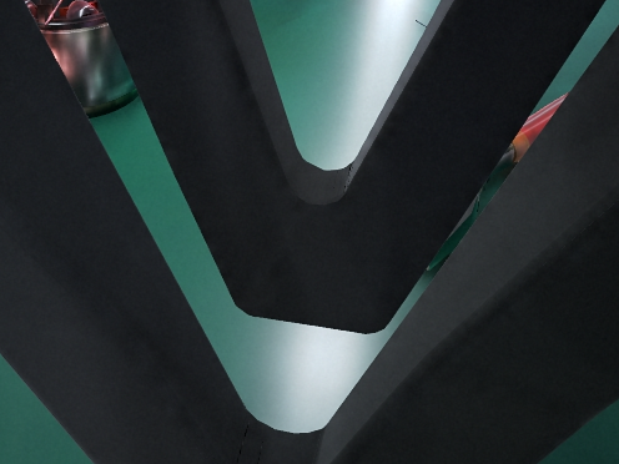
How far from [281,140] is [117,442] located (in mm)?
37

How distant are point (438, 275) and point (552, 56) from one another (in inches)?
1.21

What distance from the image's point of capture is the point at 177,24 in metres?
0.089

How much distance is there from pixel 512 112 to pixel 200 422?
3.8cm

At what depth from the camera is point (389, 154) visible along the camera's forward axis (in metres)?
0.092

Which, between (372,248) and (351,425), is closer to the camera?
(351,425)

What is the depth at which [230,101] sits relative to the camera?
0.092 meters

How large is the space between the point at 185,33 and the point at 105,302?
0.122 ft

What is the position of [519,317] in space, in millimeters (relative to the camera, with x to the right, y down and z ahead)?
(10, 4, 50)

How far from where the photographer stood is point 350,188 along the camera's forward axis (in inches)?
3.74

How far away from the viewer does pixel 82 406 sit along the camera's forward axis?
6.6 centimetres

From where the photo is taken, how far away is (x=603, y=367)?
5.2cm

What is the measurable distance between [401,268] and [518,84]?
0.070 ft

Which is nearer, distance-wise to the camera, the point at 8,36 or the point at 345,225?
the point at 8,36

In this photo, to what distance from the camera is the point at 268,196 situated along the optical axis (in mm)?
97

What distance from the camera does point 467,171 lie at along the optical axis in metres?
0.092

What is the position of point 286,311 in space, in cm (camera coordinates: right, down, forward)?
(-0.2, 0.8, 10.5)

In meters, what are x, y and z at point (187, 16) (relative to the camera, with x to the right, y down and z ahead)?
(-0.010, -0.018, 0.088)

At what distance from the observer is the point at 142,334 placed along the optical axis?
2.42 inches

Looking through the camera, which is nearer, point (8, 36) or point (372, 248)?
point (8, 36)
